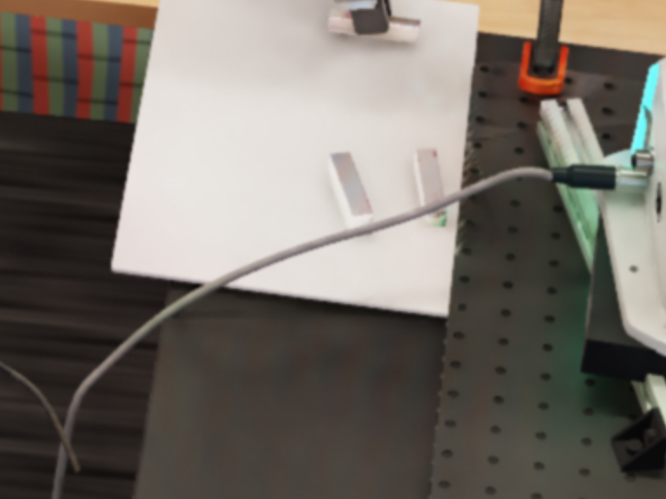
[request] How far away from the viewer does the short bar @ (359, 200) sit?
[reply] About 2.60m
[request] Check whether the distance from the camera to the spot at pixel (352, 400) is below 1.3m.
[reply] No
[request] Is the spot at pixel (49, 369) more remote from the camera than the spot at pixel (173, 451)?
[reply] Yes
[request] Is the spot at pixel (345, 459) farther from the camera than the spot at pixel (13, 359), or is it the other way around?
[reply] The spot at pixel (13, 359)
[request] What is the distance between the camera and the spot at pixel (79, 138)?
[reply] About 3.91m
